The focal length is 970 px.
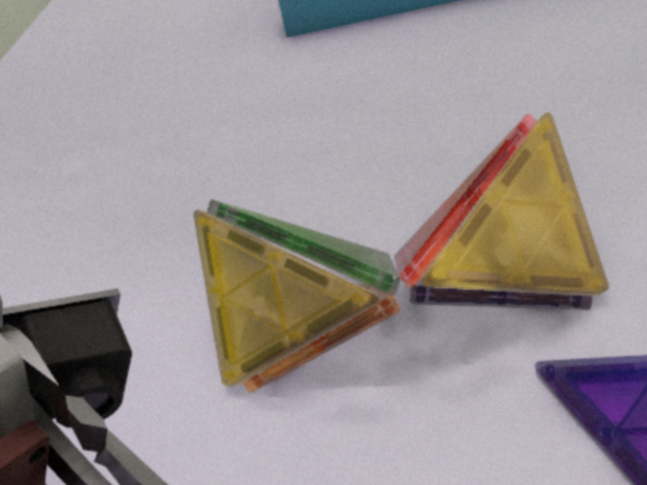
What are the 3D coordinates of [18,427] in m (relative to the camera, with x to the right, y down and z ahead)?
(-0.063, 0.038, 0.193)

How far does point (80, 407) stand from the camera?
7.35 inches

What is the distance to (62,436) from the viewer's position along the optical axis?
20.1 centimetres

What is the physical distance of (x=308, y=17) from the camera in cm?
57.0

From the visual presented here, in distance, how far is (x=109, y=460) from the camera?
185 mm

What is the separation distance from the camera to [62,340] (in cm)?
22.5

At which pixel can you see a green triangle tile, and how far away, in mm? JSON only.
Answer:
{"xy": [324, 246], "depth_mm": 328}

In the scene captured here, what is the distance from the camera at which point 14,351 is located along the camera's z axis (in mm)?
187

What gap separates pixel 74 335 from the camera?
227mm

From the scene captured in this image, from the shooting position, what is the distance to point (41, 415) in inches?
7.95
